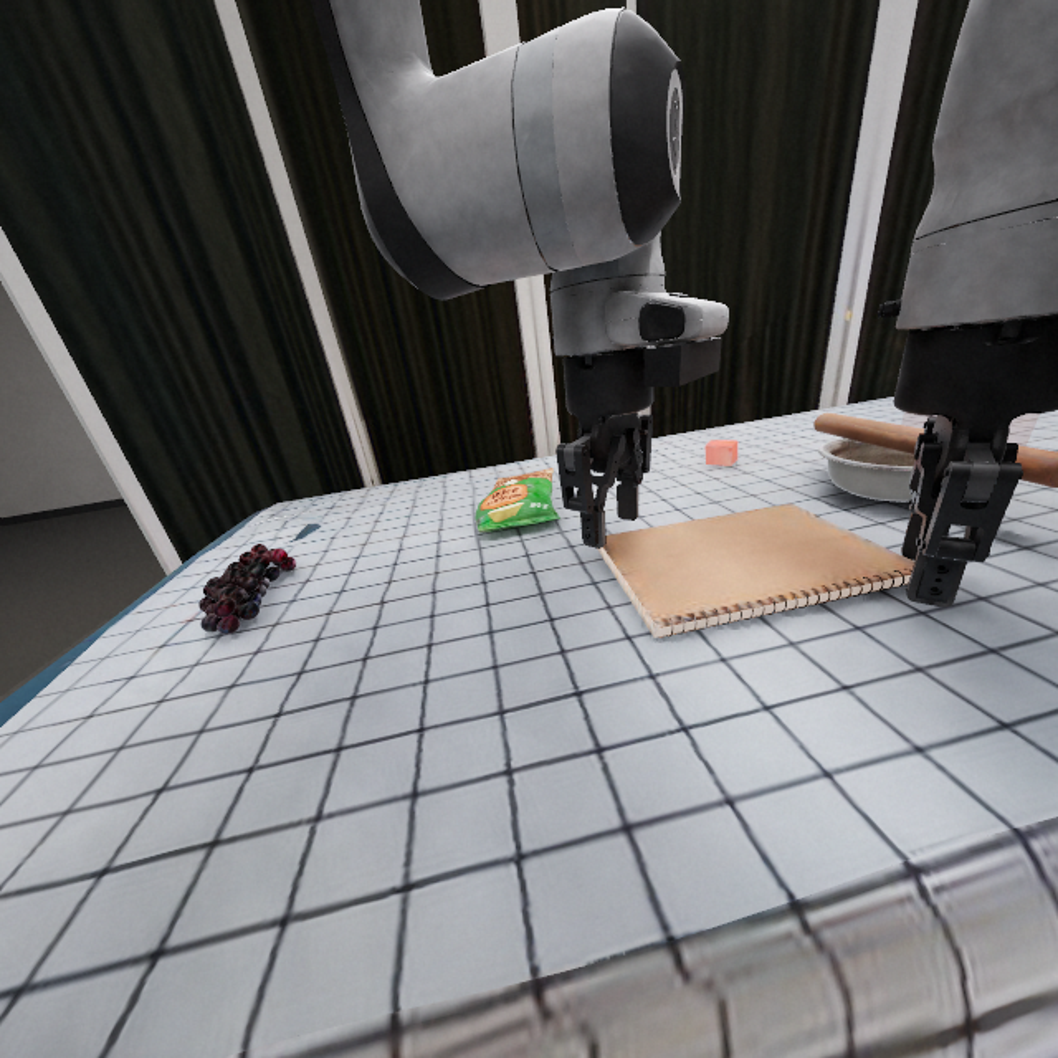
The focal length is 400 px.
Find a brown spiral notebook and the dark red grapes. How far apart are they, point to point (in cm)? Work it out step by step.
Brown spiral notebook: pixel (761, 582), depth ≈ 30.4 cm
Dark red grapes: pixel (250, 577), depth ≈ 38.6 cm
Difference across the image ≈ 45.1 cm
Depth difference = 38.6 - 30.4 = 8.2 cm
Distance = √(difference across the image² + depth difference²) = √(45.1² + 8.2²) = 45.8 cm
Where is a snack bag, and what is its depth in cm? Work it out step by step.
Position in the image: (498, 505)
Edges: (476, 509), (551, 494)
Apparent span = √((551 - 476)² + (509 - 494)²) = 76 px
Actual span ≈ 10.3 cm
Distance = focal length × actual span / apparent span = 400 × 10.3 / 76 = 54.2 cm
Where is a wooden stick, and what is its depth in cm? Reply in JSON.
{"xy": [843, 427], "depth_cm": 47.5}
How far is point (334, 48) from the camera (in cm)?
18.9
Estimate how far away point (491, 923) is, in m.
0.151
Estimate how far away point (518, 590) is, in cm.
36.1
